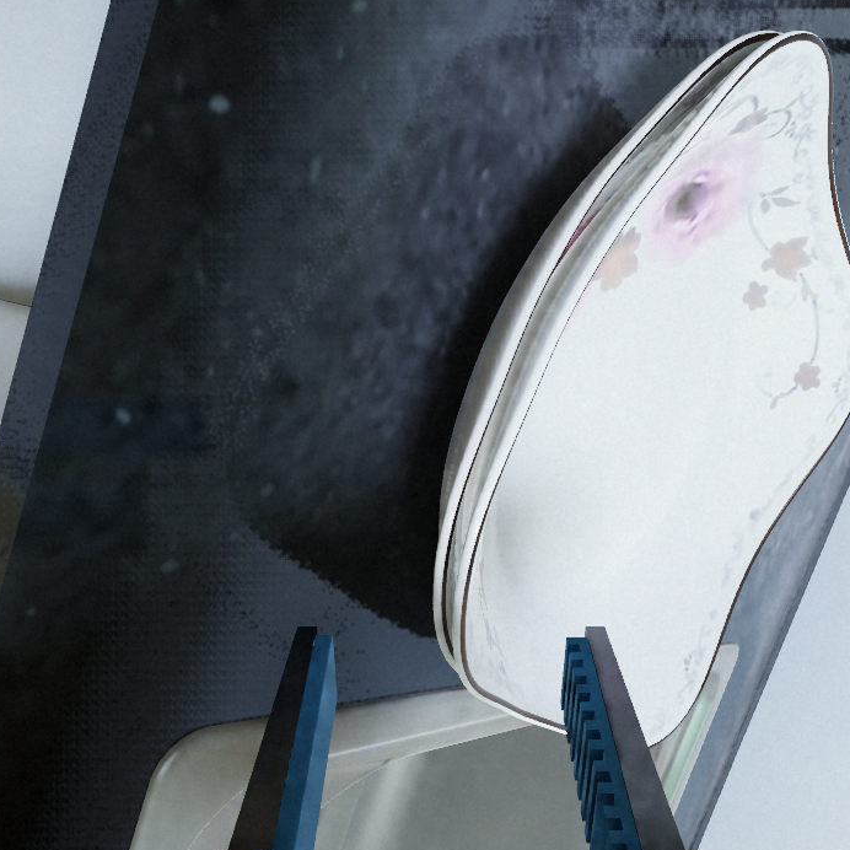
left or right from the jaws to the spot at pixel 90,644 = left
left or right from the jaws to the spot at pixel 601,570 = right
left or right from the jaws to the spot at pixel 679,77 = right
depth at the spot at pixel 90,644 = 157 millimetres
the spot at pixel 601,570 along-axis distance ahead of gripper = 105 millimetres
